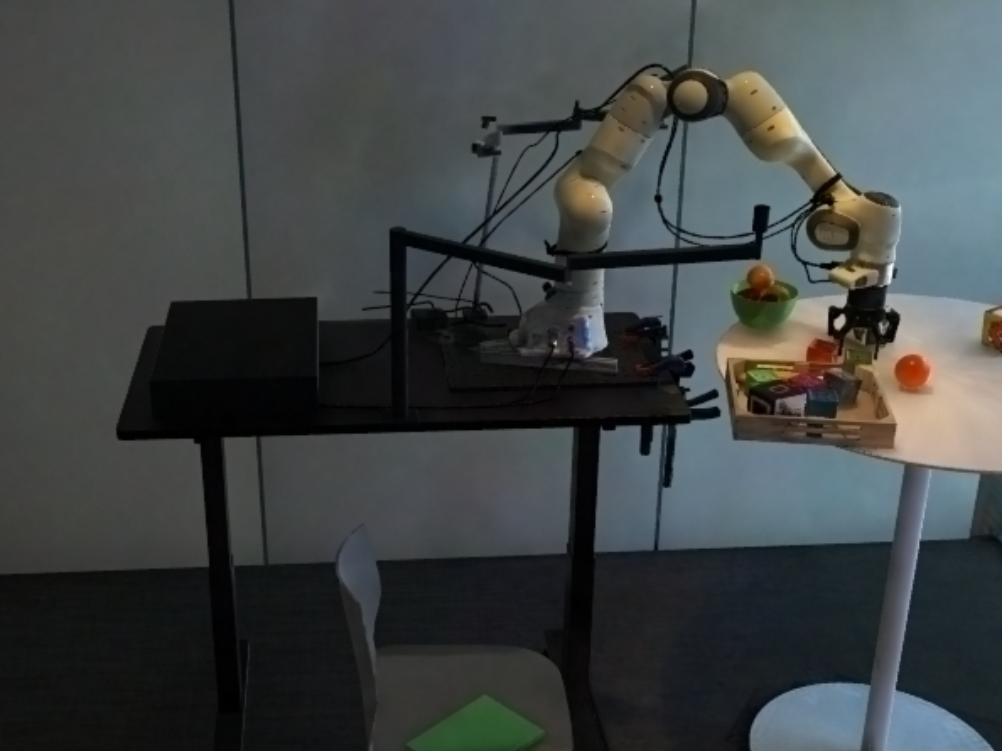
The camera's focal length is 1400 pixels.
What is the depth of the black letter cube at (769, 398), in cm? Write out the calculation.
Actual size ≈ 11.0 cm
Edges: (747, 398), (805, 398)
Size in pixels = 805 − 747 = 58 px
Depth = focal length × actual size ÷ size in pixels = 1400 × 11.0 ÷ 58 = 265.5 cm
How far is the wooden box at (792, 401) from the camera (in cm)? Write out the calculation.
Actual size ≈ 31.0 cm
Edges: (727, 398), (890, 407)
Size in pixels = √((890 − 727)² + (407 − 398)²) = 163 px
Depth = focal length × actual size ÷ size in pixels = 1400 × 31.0 ÷ 163 = 266.3 cm
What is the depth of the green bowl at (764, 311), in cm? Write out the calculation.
Actual size ≈ 13.8 cm
Edges: (732, 304), (794, 304)
Size in pixels = 794 − 732 = 62 px
Depth = focal length × actual size ÷ size in pixels = 1400 × 13.8 ÷ 62 = 311.6 cm
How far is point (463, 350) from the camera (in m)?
3.245
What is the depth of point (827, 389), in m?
2.861
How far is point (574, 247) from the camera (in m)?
3.031
